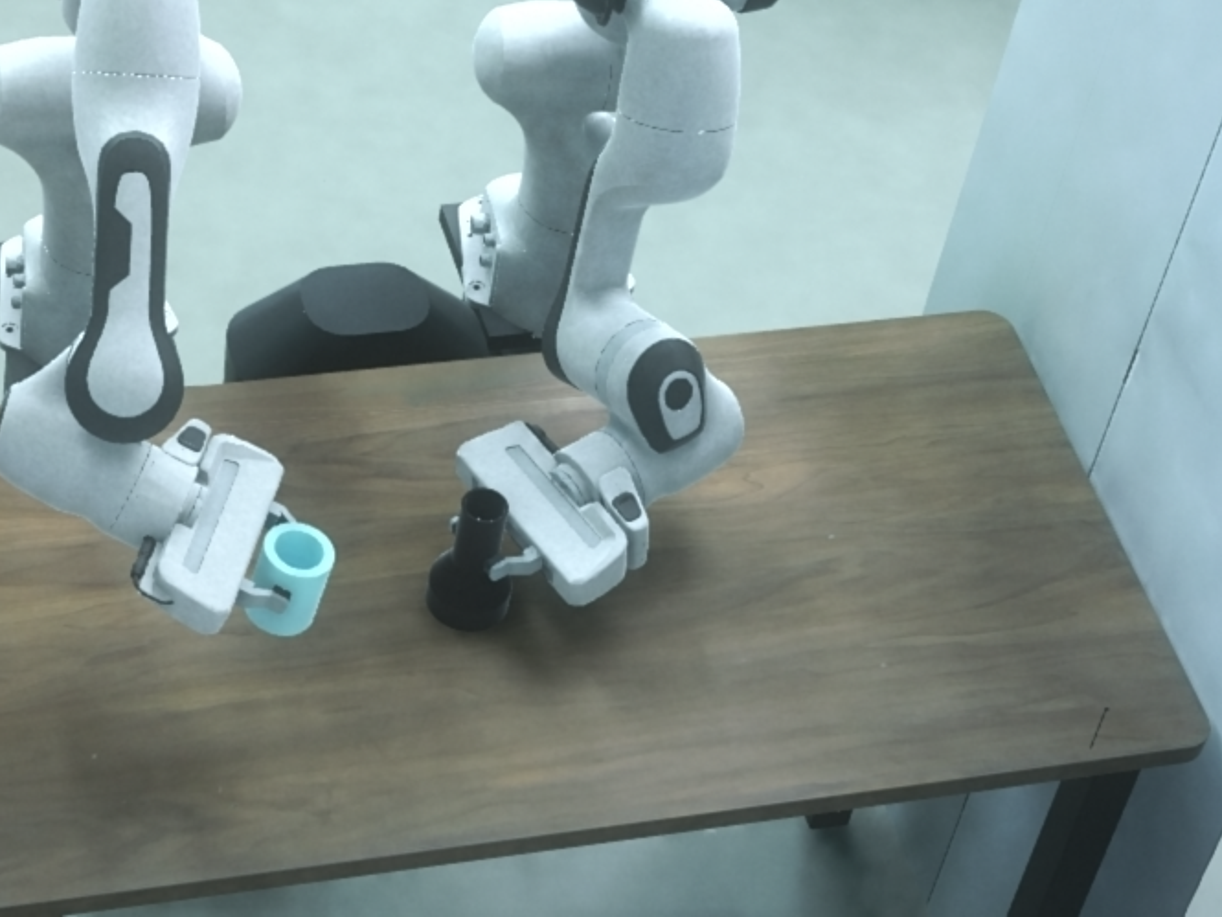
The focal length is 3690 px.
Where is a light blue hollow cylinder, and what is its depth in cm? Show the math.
Pixel: (291, 544)
Opposite edges: (255, 568), (323, 590)
Size in pixels = sqrt((323 - 255)^2 + (590 - 568)^2) = 71 px
Actual size ≈ 6.3 cm
Distance from the camera = focal length * actual size / size in pixels = 3690 * 6.3 / 71 = 327.4 cm
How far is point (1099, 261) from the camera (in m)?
3.663
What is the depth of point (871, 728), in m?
3.446
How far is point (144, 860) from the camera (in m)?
3.230
